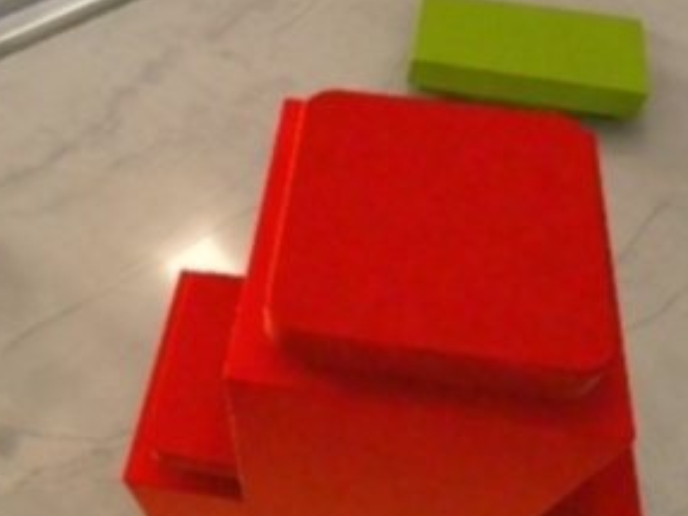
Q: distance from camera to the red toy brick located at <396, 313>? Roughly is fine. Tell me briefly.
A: Close to 5 cm.
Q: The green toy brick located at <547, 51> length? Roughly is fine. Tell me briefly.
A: Approximately 6 cm.
